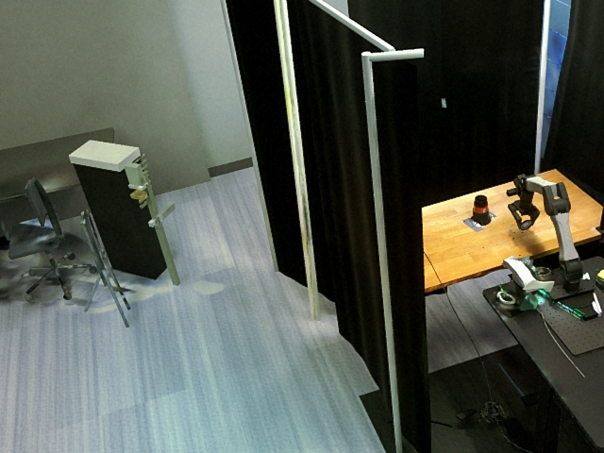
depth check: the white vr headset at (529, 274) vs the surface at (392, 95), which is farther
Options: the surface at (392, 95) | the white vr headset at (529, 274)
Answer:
the white vr headset at (529, 274)
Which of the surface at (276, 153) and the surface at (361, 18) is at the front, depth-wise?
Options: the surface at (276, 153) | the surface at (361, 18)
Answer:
the surface at (361, 18)
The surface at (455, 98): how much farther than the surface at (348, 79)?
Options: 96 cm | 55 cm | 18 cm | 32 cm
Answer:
96 cm
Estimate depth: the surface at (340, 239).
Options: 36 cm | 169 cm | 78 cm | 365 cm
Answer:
365 cm
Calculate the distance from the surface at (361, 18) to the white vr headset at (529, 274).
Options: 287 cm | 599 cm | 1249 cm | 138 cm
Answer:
138 cm
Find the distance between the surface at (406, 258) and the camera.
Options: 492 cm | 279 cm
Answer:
279 cm
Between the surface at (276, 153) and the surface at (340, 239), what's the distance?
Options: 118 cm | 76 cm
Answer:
76 cm
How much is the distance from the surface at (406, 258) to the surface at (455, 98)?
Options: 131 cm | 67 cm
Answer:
131 cm
